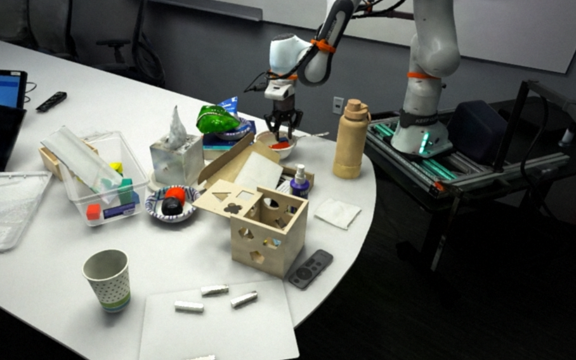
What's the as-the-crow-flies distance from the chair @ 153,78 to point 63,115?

Around 1.23m

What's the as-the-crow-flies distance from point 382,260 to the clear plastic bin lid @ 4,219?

Around 1.68m

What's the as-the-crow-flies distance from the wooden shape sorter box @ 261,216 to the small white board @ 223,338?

Around 0.34m

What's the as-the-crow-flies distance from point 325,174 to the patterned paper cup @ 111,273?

Around 0.73m

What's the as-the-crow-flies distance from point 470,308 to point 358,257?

Around 0.58m

